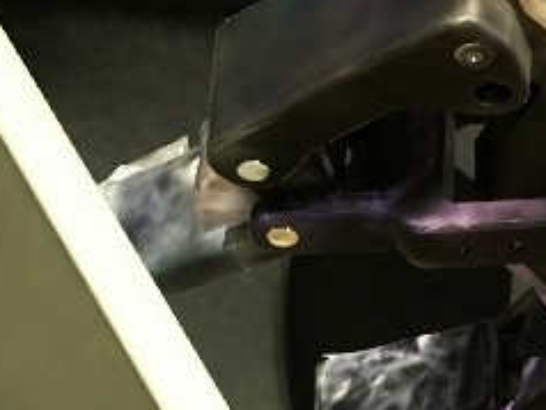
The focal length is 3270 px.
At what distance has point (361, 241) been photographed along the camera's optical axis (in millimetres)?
538

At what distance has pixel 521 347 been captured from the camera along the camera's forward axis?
59.0 centimetres

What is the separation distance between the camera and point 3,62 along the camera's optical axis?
546 mm

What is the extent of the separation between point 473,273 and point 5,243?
6.042ft

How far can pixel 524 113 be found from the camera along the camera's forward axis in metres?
0.531

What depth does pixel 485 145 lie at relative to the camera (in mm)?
539

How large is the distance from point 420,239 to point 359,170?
2.4 cm

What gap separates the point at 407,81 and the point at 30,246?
0.082m

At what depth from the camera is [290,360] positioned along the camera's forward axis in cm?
236.9

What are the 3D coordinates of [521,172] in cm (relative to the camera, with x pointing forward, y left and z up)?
(52.5, -4.0, 0.5)

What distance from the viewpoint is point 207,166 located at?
541mm

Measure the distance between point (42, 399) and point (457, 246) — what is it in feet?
0.314

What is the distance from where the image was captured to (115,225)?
53.0cm

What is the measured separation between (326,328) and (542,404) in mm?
1789

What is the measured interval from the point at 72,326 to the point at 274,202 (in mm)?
40

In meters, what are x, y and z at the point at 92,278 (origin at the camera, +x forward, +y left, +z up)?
(0.524, 0.029, -0.012)

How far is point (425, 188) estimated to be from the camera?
53.2 centimetres

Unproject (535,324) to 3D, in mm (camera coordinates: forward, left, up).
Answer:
(584, -47, -21)
